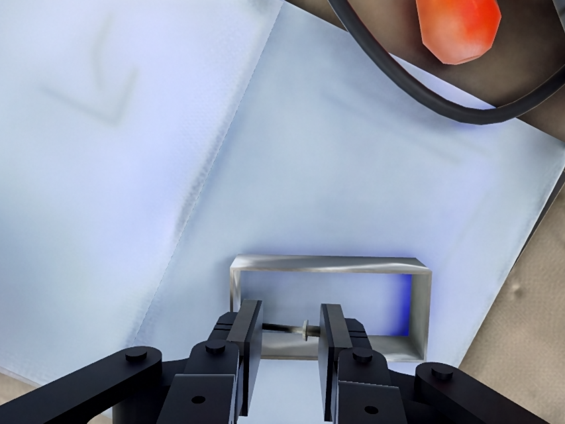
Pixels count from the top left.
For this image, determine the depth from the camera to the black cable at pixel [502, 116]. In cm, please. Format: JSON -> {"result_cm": 17.4}
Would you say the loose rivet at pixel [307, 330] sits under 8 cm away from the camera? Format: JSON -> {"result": false}
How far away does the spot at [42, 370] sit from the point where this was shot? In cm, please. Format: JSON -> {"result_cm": 21.3}
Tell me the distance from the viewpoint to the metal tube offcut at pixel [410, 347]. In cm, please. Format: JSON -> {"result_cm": 19.2}
